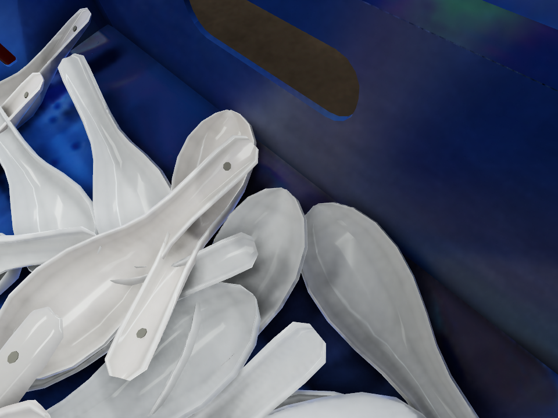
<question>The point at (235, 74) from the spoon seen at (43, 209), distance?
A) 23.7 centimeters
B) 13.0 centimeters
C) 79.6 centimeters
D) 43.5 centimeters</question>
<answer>B</answer>
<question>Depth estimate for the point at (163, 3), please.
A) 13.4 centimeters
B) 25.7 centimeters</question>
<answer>A</answer>
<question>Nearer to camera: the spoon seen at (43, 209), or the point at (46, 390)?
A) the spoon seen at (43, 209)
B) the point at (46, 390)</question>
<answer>B</answer>
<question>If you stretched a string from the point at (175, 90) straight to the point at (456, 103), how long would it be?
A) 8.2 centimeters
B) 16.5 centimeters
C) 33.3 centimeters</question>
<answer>B</answer>
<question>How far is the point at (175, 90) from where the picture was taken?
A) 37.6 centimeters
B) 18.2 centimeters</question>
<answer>B</answer>
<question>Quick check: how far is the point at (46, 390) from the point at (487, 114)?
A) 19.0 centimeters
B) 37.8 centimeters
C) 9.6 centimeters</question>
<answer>A</answer>
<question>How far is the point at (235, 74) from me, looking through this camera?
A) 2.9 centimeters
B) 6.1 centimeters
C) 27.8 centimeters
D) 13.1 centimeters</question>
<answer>D</answer>
